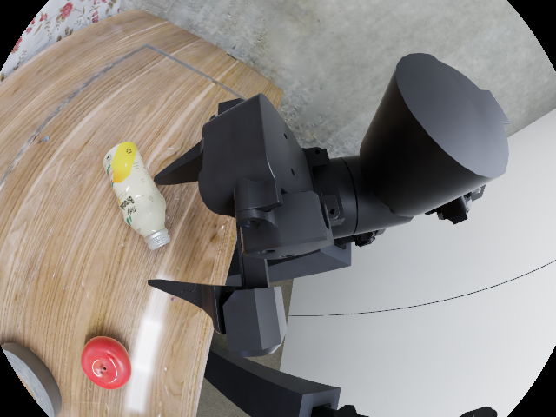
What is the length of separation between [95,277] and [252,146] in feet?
1.069

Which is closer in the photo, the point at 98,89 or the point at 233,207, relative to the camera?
the point at 233,207

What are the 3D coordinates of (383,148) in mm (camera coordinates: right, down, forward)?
(41, -24, 74)

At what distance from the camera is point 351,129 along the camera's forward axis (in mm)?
830

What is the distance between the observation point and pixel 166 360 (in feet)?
0.781

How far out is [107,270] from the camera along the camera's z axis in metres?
0.239

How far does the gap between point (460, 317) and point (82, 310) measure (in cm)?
110.3

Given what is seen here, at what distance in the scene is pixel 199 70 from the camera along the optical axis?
512 mm

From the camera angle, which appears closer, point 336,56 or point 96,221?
point 96,221

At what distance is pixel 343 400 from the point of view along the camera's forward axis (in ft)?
2.394

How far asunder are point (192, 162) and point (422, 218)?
1.099 meters

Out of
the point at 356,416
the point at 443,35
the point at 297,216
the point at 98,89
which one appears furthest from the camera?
the point at 443,35

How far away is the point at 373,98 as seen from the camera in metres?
0.692

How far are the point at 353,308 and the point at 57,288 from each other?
1186 millimetres

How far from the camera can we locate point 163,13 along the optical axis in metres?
0.480

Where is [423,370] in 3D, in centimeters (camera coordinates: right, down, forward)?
(59.5, 66.3, 54.7)

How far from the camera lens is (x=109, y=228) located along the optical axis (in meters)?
0.262

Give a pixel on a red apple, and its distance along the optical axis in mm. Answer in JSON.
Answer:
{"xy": [107, 362], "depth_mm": 144}
